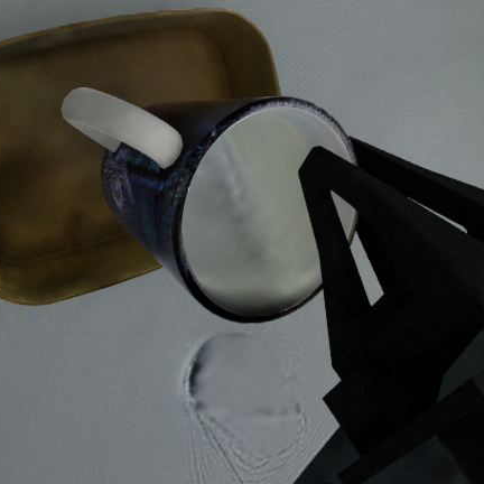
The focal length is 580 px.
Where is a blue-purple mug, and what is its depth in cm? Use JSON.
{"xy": [197, 177], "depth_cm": 26.9}
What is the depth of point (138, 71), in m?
0.304
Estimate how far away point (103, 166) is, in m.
0.238
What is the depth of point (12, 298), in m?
0.259
